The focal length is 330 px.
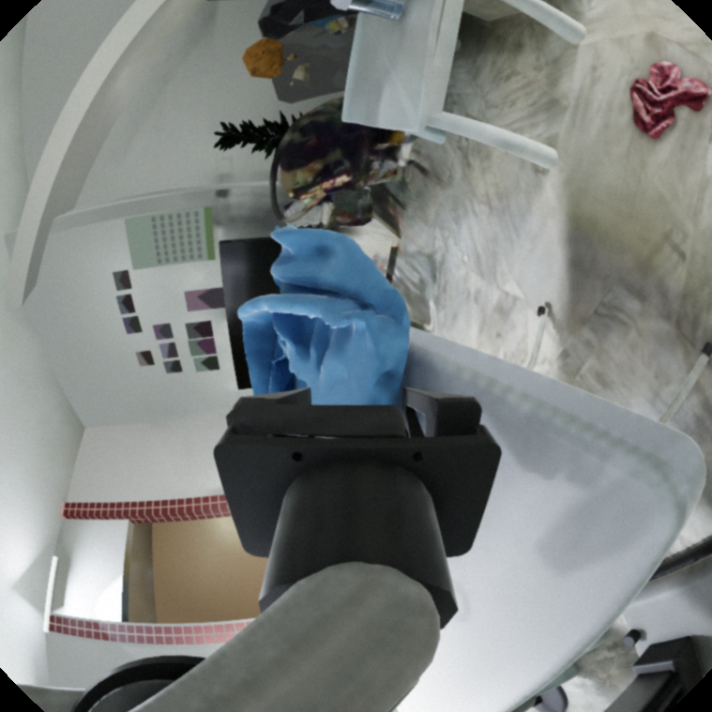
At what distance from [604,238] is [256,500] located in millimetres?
954

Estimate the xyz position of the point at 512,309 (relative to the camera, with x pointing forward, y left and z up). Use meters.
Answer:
(1.048, -0.549, 0.164)

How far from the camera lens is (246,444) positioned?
103 mm

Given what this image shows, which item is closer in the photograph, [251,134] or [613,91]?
[613,91]

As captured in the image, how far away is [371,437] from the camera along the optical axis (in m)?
0.108

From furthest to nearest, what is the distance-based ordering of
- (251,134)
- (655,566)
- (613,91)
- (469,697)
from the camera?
(251,134), (613,91), (469,697), (655,566)

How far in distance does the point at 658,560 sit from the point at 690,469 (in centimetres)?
3.7

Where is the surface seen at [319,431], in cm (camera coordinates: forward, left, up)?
(11.5, 1.3, -2.7)

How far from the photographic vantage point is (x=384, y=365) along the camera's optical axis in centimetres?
20.1

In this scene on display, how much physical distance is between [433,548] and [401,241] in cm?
185.2

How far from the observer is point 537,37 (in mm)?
584

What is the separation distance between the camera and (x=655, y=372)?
0.560m

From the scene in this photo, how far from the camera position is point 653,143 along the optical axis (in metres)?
0.424

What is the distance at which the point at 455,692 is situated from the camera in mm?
194

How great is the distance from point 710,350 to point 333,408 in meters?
0.798

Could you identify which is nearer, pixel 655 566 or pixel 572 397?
pixel 655 566

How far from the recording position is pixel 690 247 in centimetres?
41.9
